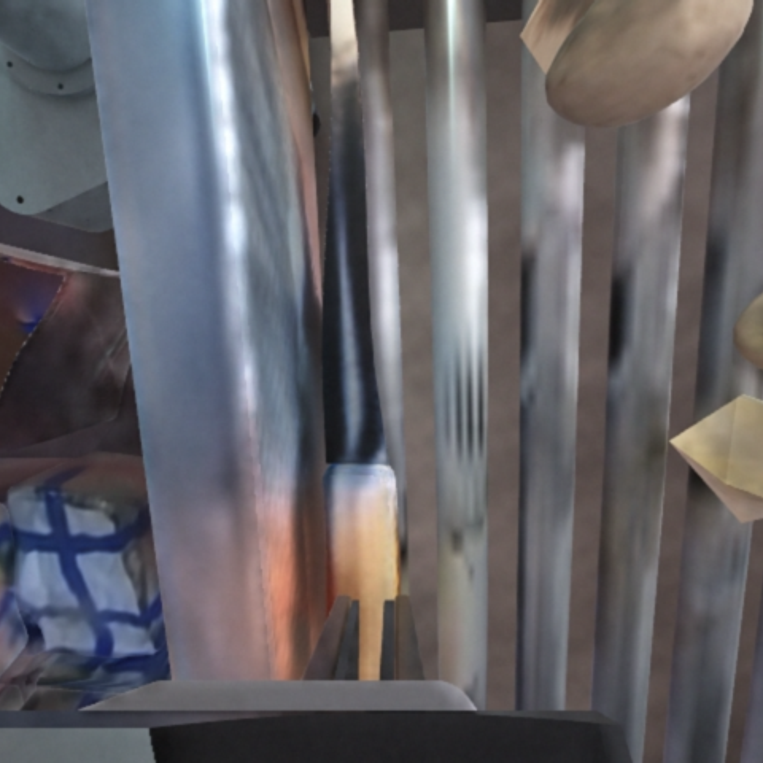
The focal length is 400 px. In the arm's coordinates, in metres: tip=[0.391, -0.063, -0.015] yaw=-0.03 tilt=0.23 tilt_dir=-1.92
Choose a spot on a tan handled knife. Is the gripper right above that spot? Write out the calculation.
Tan handled knife: at (353, 555)
Going straight down, the gripper lands at: (382, 588)
Offset right in the picture: about -0.009 m
Offset up in the picture: about 0.012 m
Picture right, in the arm's axes = (cos(yaw), sin(yaw)) = (cos(-0.03), sin(-0.03)) = (1.000, -0.030)
Picture up, in the arm's axes = (-sin(yaw), cos(yaw)) = (0.030, 1.000)
Move = offset right * picture right + offset up * picture up = -0.009 * (1.000, -0.030) + 0.012 * (0.030, 1.000) = (-0.009, 0.012) m
Goal = tip + move = (0.391, -0.063) + (-0.009, 0.012) = (0.382, -0.051) m
Length of the move = sqrt((-0.009)^2 + 0.012^2) = 0.015 m
Lined up (within 0.02 m)? 0.015 < 0.02, so yes
